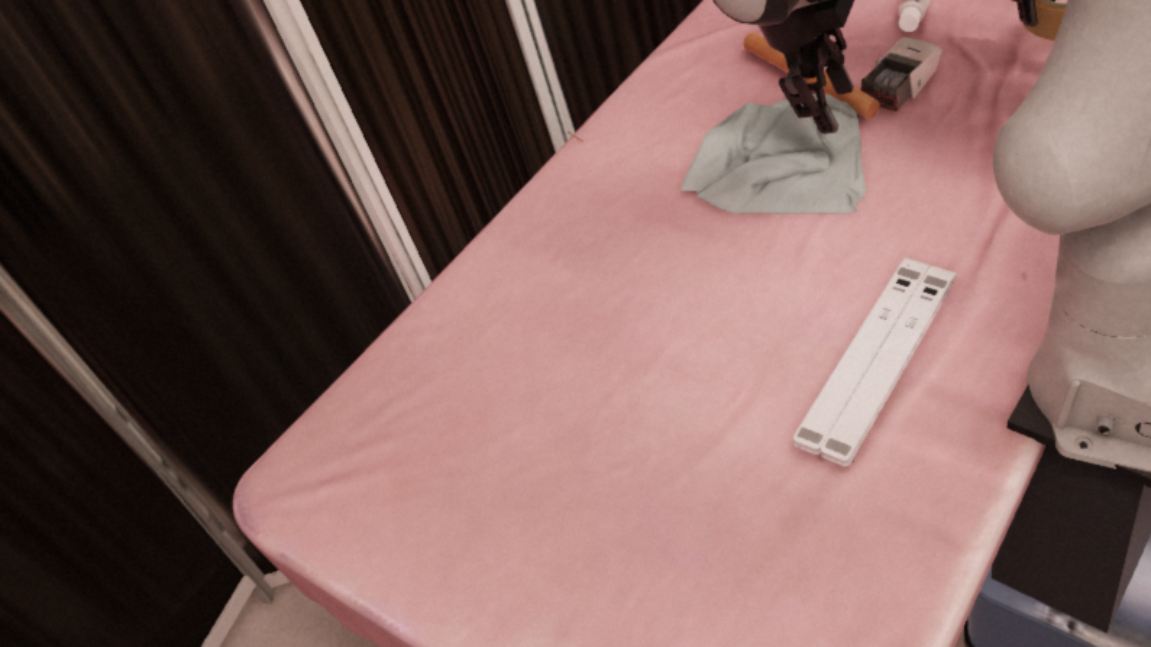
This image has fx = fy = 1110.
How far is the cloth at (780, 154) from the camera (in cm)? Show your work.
Real size: about 20.8 cm
Edge pixels: (696, 154), (861, 154)
Apparent size = 861 - 696 = 165 px
Distance = focal length * real size / apparent size = 1110 * 20.8 / 165 = 139.9 cm
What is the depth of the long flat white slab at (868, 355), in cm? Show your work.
Real size: about 6.4 cm
Edge pixels: (850, 345), (901, 374)
Apparent size = sqrt((901 - 850)^2 + (374 - 345)^2) = 59 px
Distance = focal length * real size / apparent size = 1110 * 6.4 / 59 = 120.4 cm
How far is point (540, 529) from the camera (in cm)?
109.2
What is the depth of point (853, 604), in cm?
98.7
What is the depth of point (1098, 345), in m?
0.978
